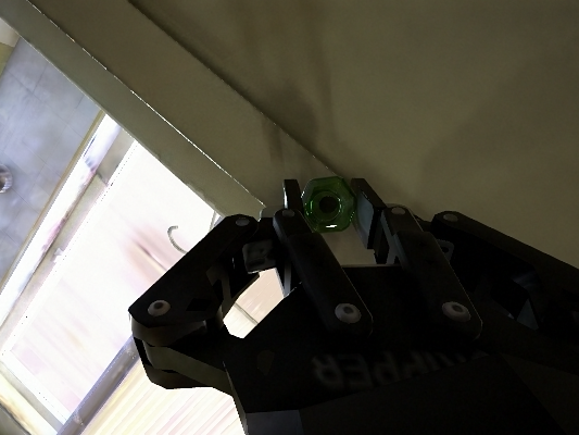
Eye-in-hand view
The depth of the spot at (435, 77) is 0.19 m.
Relative to the camera, the spot at (500, 280) sits at a depth of 0.11 m.
A straight line from the spot at (347, 139) to the spot at (512, 8) would be 0.12 m long.
Between the spot at (500, 280) and the spot at (489, 175), the distance is 0.10 m.
Straight-line distance, the spot at (435, 77) to the spot at (571, 108): 0.08 m.
